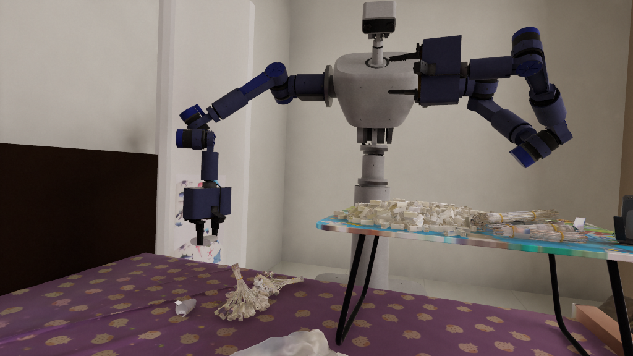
the point at column 118, row 89 z-depth - 1.28 m.
nearer the camera, the point at column 361, row 277 or the point at column 264, row 232 - The point at column 361, row 277.
farther object (the point at column 75, row 230 | the point at column 449, row 219) - The point at column 75, row 230.
the point at column 518, row 219 distance from lens - 0.63 m.
the point at column 121, row 139 camera range - 1.30 m.
spatial distance the point at column 449, row 219 to the point at column 361, row 277 - 0.82 m.
real distance the point at column 264, row 232 to the point at column 121, row 139 - 1.51 m.
